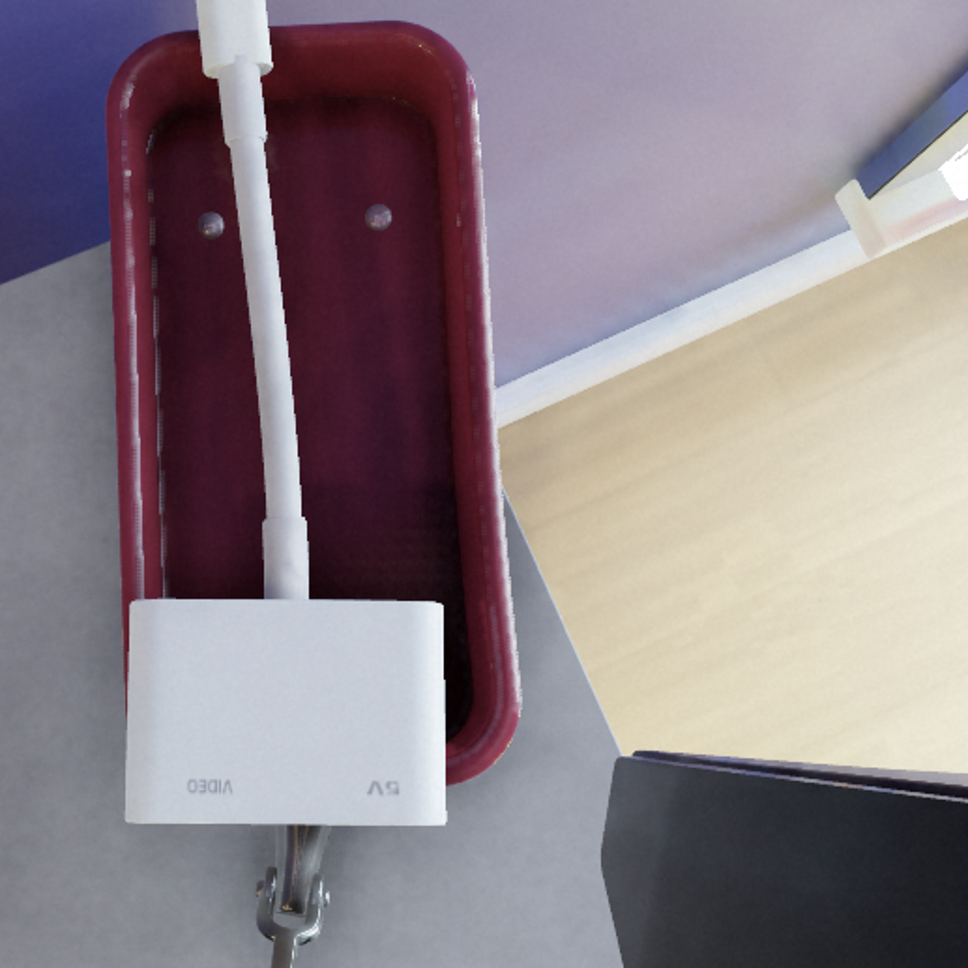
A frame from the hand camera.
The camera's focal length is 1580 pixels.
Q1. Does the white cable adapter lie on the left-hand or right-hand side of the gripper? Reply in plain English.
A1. Looks like left.

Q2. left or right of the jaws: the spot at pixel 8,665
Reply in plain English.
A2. Left.

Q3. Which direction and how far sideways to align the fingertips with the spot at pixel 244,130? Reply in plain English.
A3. 0.6 cm left, approximately.

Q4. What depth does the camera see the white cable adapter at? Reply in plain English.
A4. Looks like 18.7 cm.

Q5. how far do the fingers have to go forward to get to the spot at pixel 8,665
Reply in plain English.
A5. 9.5 cm along the approach axis.

